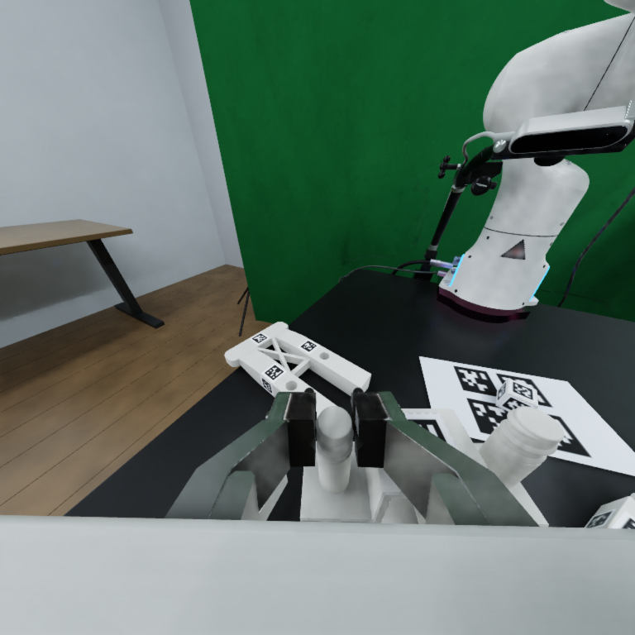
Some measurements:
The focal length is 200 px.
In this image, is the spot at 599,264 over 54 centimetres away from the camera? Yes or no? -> Yes.
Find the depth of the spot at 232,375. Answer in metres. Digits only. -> 0.310
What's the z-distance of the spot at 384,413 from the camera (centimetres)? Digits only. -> 6.2
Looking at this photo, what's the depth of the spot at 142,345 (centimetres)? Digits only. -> 143.5
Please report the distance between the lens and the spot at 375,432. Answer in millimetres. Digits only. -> 61
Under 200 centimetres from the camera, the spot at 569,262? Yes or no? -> Yes.
